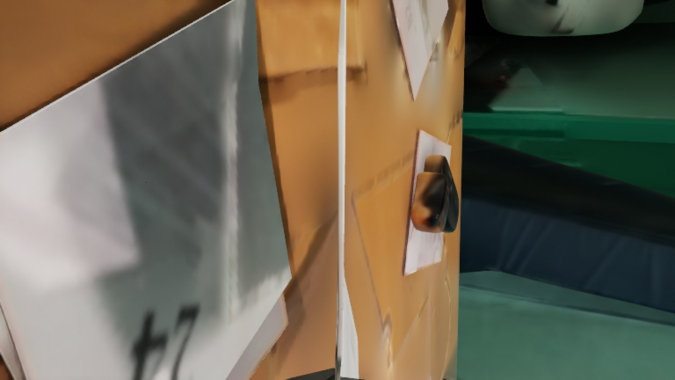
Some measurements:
the surface at <79, 287> vs the surface at <497, 238> nearer camera = surface at <79, 287>
Distance (the surface at <177, 123>, the surface at <79, 287>) (millimeters) = 50
depth reading for the surface at <177, 123> (millimeters) = 159
the surface at <528, 223> depth value (millimeters) = 748
larger camera distance the surface at <218, 274> or the surface at <537, 200> = surface at <537, 200>
point-to-point distance the surface at <218, 274>–the surface at <537, 200> (millimeters) = 650
depth at the surface at <206, 200> (millimeters) = 174
